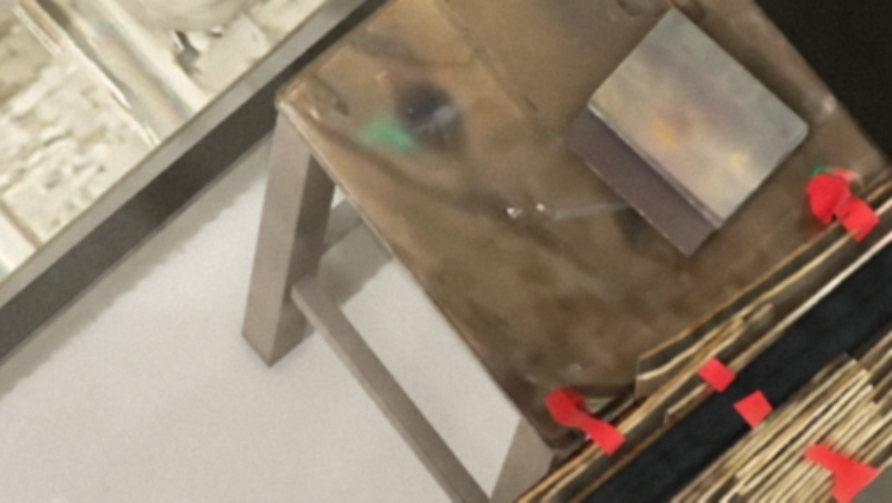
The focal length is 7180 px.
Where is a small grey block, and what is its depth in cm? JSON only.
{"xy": [677, 103], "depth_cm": 459.2}
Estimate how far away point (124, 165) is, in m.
4.55
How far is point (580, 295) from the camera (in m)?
4.58
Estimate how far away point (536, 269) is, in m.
4.58
